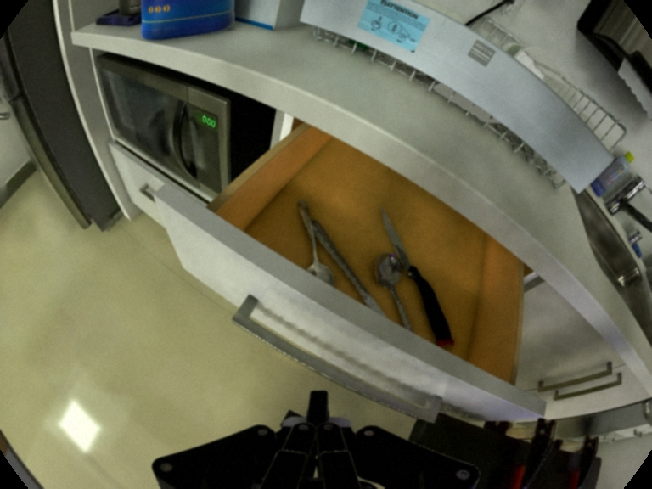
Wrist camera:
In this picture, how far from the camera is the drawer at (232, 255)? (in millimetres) 195 millimetres
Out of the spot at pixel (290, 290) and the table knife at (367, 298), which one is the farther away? The table knife at (367, 298)
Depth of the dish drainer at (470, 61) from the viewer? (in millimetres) 273 millimetres
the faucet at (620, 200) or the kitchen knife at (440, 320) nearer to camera The kitchen knife
